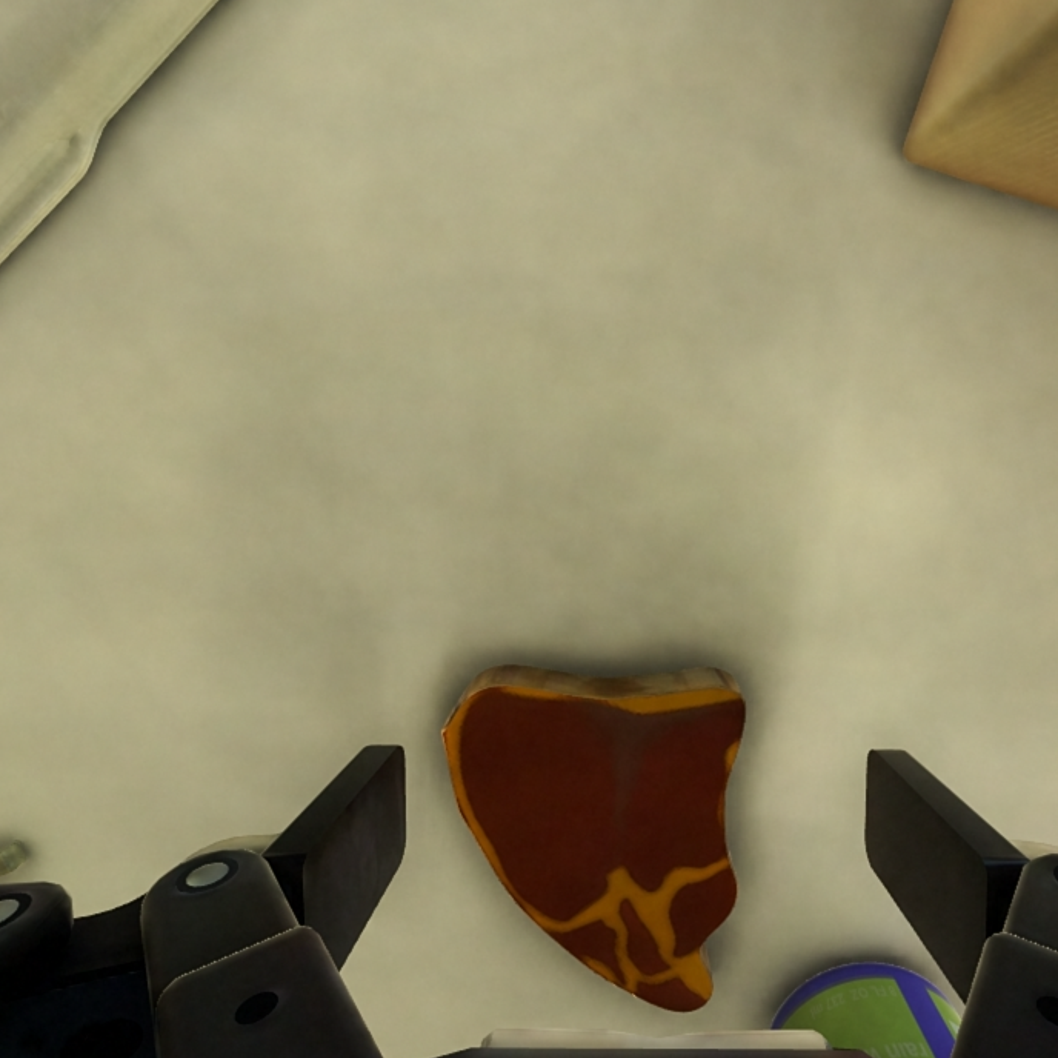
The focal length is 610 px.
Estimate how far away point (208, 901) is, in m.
0.065
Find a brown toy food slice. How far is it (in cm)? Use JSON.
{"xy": [648, 758], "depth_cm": 13.2}
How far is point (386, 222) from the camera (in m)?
0.123
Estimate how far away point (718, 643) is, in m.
0.140
